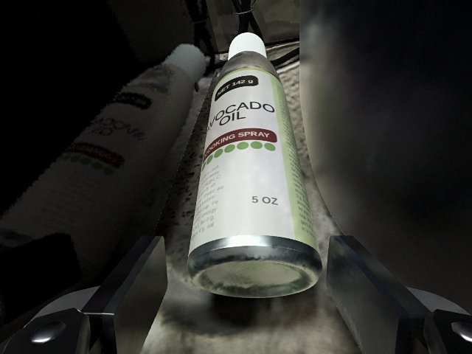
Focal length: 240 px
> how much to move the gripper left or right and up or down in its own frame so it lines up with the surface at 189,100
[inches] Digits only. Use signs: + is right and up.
-1.4, 2.6
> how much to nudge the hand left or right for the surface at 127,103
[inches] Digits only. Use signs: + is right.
-2.0
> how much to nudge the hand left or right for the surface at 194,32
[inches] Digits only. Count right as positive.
-1.4
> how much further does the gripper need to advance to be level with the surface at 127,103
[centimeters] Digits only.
2.4
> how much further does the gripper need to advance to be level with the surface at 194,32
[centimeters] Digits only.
11.2
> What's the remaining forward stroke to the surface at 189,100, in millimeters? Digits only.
88
